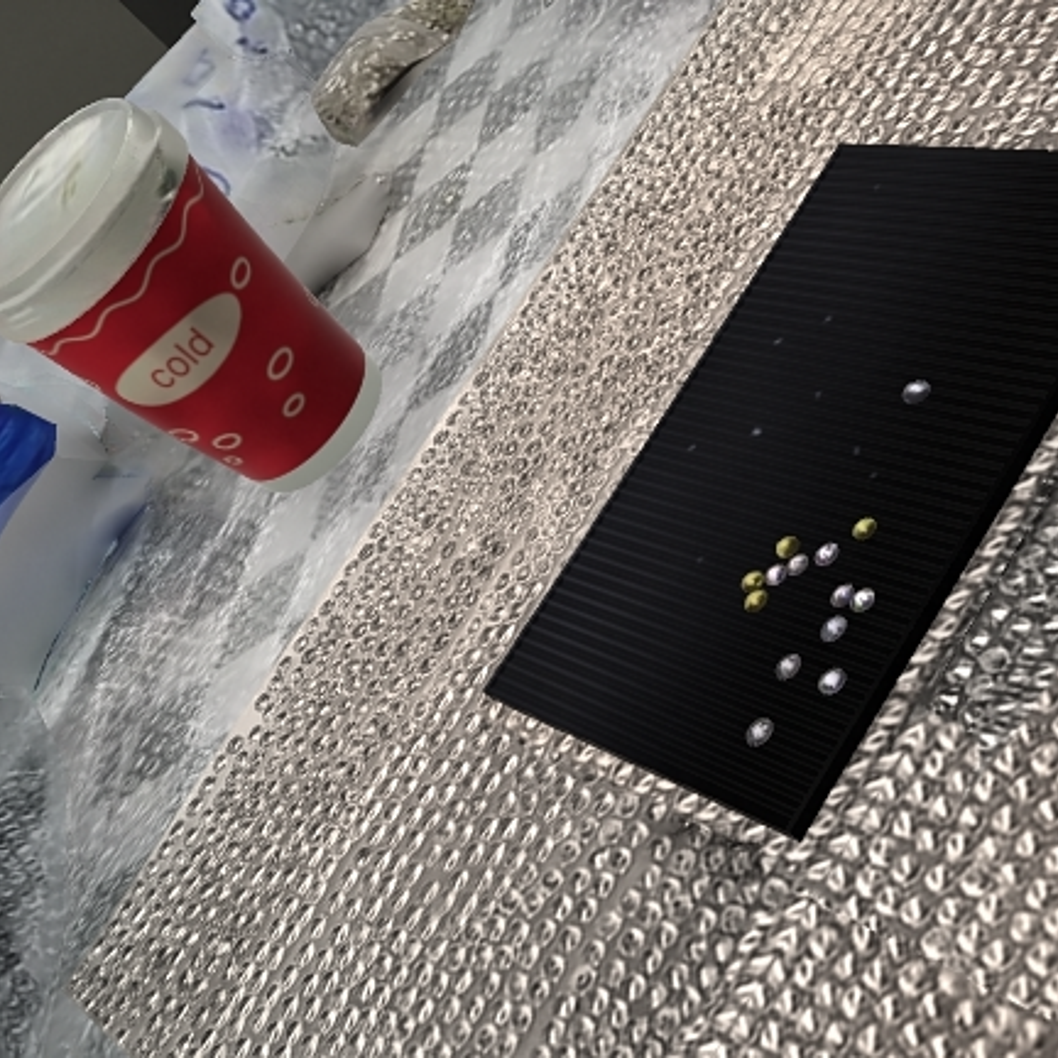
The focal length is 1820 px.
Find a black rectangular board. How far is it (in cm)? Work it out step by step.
Pixel: (819, 454)
Opposite edges: (640, 768), (1011, 149)
Apparent span = √((1011 - 640)² + (768 - 149)²) = 722 px
Real span ≈ 17.8 cm
Distance from the camera = focal length × real span / apparent span = 1820 × 17.8 / 722 = 44.9 cm
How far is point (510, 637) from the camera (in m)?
0.48
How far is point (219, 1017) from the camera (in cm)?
47.1
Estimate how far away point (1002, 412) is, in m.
0.40
